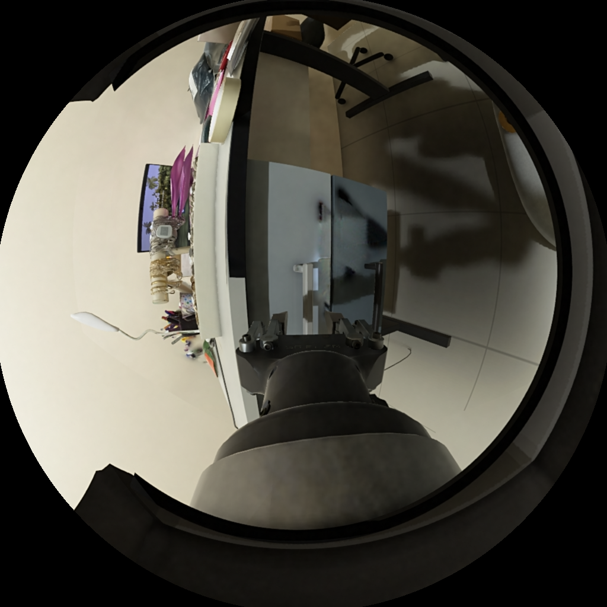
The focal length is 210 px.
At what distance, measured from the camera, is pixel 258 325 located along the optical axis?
0.146m

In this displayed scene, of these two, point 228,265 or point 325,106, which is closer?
point 228,265

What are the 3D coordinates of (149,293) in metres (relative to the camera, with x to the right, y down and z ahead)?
(-0.586, -0.037, 0.661)

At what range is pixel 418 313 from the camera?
773mm

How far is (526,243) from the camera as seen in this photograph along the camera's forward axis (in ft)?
1.199

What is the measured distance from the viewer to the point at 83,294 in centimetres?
50.4

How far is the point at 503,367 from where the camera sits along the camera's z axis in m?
0.464

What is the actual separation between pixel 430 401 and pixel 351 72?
143.7 cm

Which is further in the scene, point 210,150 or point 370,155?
point 370,155

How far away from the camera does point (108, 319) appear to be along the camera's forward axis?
57.7cm

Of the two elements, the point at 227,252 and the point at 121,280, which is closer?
the point at 227,252

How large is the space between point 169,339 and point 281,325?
76.3 centimetres

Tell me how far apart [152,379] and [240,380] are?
871 millimetres

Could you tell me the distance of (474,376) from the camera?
563 millimetres

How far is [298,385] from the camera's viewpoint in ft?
0.231

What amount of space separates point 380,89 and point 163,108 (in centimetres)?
97.2

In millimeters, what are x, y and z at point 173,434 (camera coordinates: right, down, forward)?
(-628, 633, 762)
